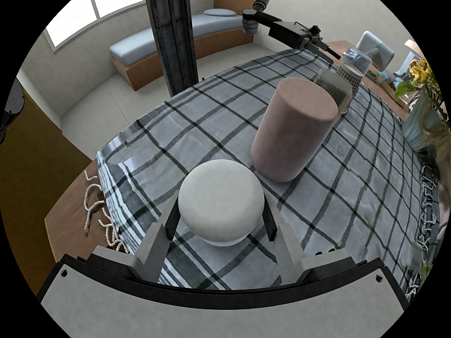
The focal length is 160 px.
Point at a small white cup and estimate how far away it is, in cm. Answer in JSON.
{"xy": [219, 186], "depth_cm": 10.3}
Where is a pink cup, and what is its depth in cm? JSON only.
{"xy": [298, 112], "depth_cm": 10.2}
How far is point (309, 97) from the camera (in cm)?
11.0
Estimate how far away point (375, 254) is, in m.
0.14
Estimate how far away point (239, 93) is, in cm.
26.4
